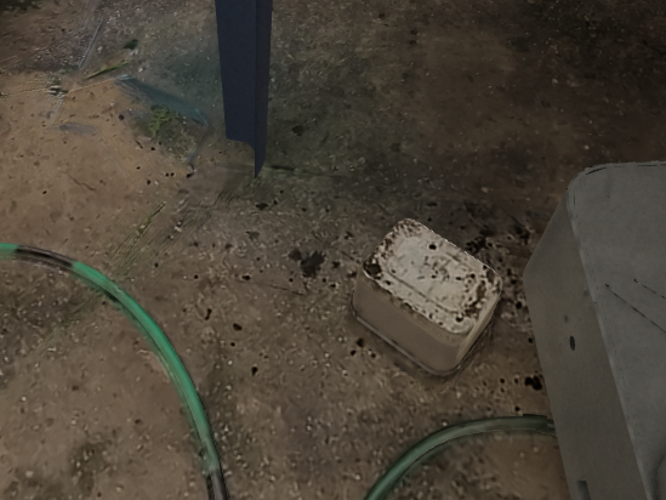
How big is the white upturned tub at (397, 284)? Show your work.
True span ≈ 17.1 cm
Edge pixels: (370, 254), (481, 336)
Span in the image = sqrt((481 - 370)^2 + (336 - 254)^2) = 138 px
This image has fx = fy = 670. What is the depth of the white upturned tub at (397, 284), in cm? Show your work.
Distance = focal length * true span / span in the image = 670 * 17.1 / 138 = 83.0 cm
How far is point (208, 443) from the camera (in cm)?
79.2
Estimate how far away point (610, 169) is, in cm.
67.8
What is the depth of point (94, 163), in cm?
103.5
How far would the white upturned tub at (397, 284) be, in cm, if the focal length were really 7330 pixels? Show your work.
Distance = focal length * true span / span in the image = 7330 * 17.1 / 138 = 908.3 cm
